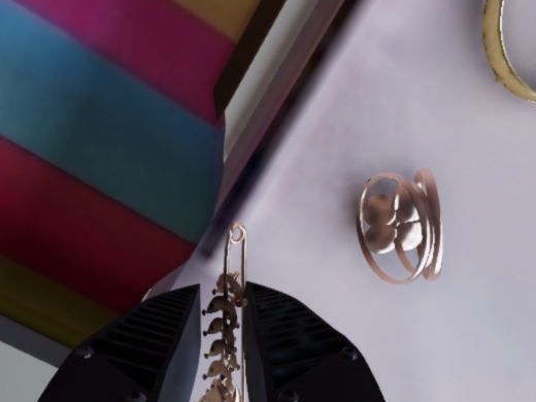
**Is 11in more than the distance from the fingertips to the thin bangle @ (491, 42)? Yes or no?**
Yes

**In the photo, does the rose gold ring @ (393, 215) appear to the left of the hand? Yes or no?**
No

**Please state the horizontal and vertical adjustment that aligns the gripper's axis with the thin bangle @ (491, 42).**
9.6cm to the right, 8.9cm up

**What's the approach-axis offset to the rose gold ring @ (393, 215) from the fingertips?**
3.9cm

